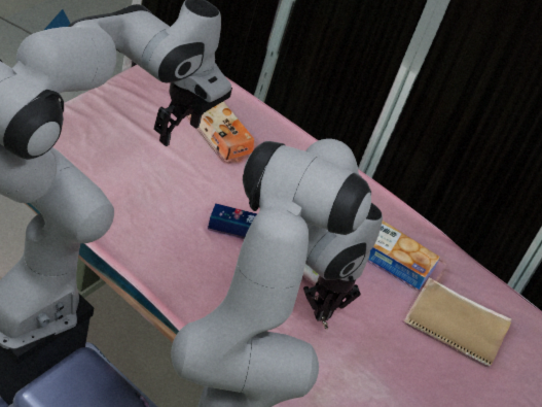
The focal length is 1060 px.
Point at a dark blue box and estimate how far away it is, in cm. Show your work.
Position in the image: (220, 212)
Opposite edges: (229, 232), (235, 208)
Span in pixels = √((235 − 229)² + (232 − 208)²) = 25 px
Physical span ≈ 6.2 cm
Depth = focal length × physical span ÷ span in pixels = 1060 × 6.2 ÷ 25 = 262.9 cm
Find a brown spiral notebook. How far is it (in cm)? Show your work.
Position in the image: (471, 338)
Opposite edges: (416, 299), (501, 343)
Span in pixels = √((501 − 416)² + (343 − 299)²) = 96 px
Physical span ≈ 21.7 cm
Depth = focal length × physical span ÷ span in pixels = 1060 × 21.7 ÷ 96 = 239.6 cm
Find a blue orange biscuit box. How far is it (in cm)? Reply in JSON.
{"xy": [402, 251], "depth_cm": 252.6}
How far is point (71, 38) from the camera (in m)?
1.747
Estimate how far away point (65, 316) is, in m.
2.214
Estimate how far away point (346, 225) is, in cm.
169.0
